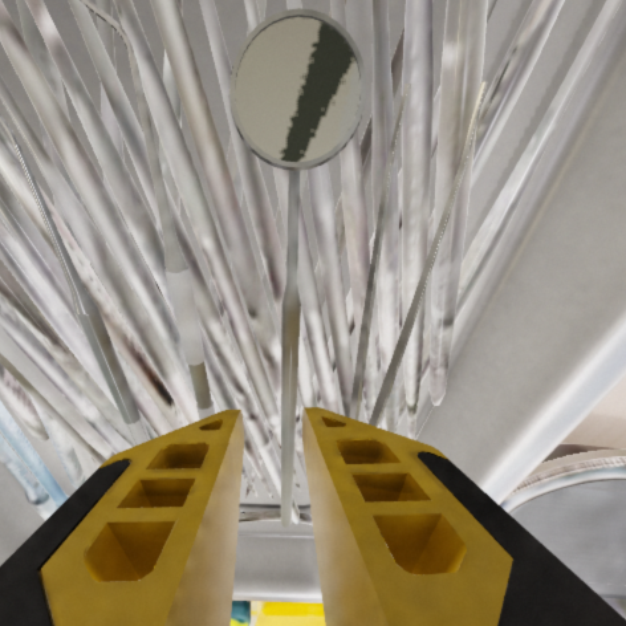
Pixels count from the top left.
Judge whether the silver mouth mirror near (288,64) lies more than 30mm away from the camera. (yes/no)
Yes.
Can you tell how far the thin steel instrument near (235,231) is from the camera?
Approx. 68mm.
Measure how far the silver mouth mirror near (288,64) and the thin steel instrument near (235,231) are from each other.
Approx. 29mm.
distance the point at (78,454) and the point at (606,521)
Approx. 265mm.
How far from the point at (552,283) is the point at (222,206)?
Approx. 81mm.
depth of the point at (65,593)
Approx. 29mm.
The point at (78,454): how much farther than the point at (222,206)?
Approx. 46mm.
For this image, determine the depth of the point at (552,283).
Approx. 85mm.
